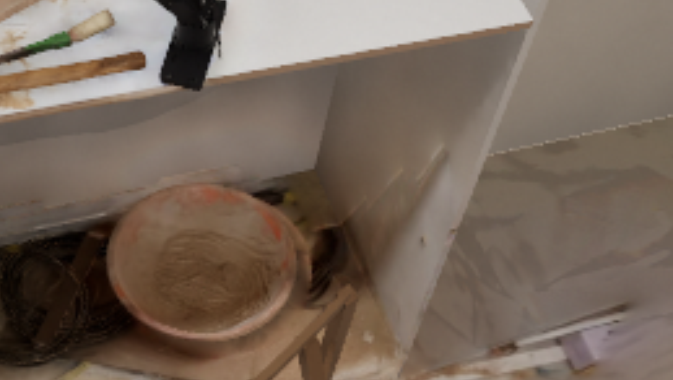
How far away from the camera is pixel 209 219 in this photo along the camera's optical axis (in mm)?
3177

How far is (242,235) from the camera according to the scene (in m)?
3.169

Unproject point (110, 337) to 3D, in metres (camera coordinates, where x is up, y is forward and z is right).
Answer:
(-0.344, 3.003, -0.530)

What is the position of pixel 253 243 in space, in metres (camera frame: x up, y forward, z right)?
(-0.131, 3.157, -0.205)

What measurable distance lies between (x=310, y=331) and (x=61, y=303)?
106.4 cm

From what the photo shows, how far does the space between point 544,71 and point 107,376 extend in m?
1.415

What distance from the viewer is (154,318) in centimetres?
298.6

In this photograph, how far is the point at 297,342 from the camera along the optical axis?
2092mm

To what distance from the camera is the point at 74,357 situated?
2.955 metres

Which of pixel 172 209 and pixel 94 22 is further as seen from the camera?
pixel 172 209

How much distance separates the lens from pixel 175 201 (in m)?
3.140

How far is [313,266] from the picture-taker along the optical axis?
126.61 inches

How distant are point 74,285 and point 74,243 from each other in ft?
0.456

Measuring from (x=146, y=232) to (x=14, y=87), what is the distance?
1232mm

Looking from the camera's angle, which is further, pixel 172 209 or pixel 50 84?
pixel 172 209

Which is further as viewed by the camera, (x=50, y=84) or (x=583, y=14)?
(x=583, y=14)

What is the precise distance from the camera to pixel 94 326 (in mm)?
2992
